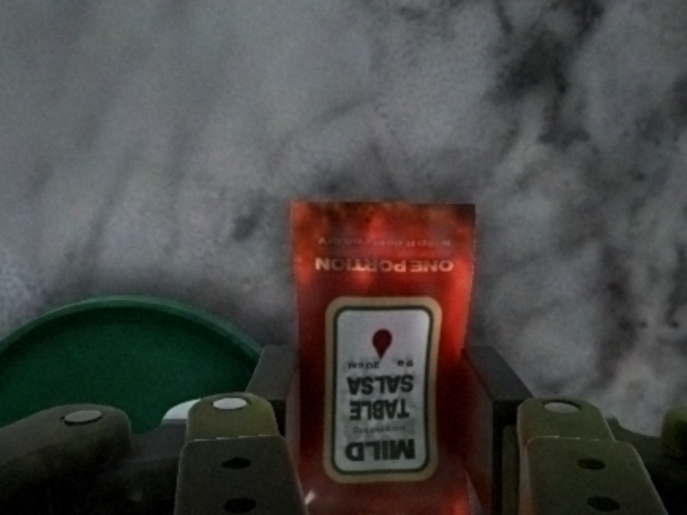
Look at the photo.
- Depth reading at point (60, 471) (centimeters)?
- 9.1 cm
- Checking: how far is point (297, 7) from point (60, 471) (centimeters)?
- 10.9 cm
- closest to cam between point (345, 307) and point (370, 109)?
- Point (345, 307)
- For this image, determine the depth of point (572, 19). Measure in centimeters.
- 16.1 cm
